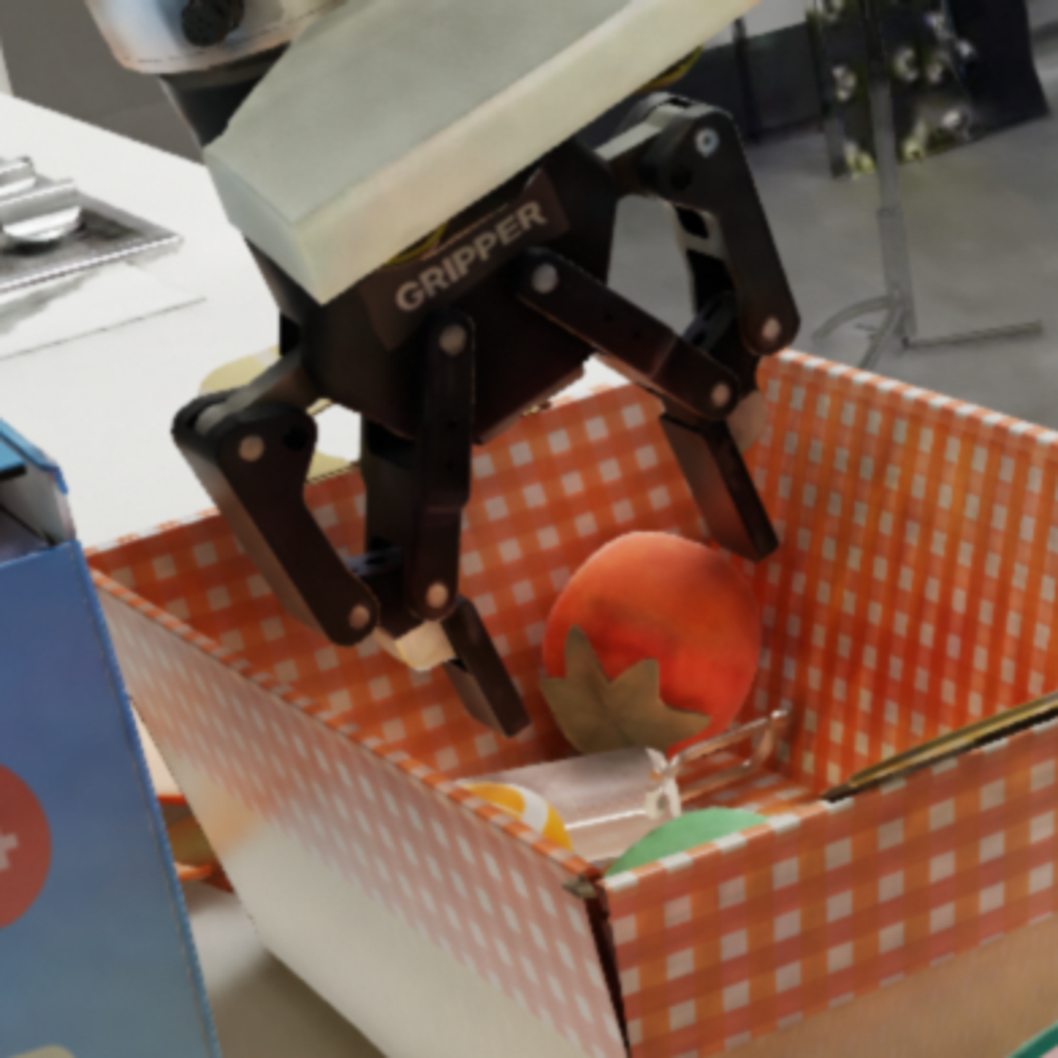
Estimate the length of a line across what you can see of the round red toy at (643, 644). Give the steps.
Physical size ≈ 5.2 cm
Edge pixels: (542, 634), (759, 656)
Apparent size = √((759 − 542)² + (656 − 634)²) = 218 px
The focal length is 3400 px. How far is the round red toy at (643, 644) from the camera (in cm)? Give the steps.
Depth = focal length × physical size / apparent size = 3400 × 5.2 / 218 = 81.1 cm
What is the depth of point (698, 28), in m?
0.65
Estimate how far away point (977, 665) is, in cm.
74.7
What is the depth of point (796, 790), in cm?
81.1
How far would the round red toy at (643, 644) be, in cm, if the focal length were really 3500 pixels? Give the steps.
Depth = focal length × physical size / apparent size = 3500 × 5.2 / 218 = 83.5 cm
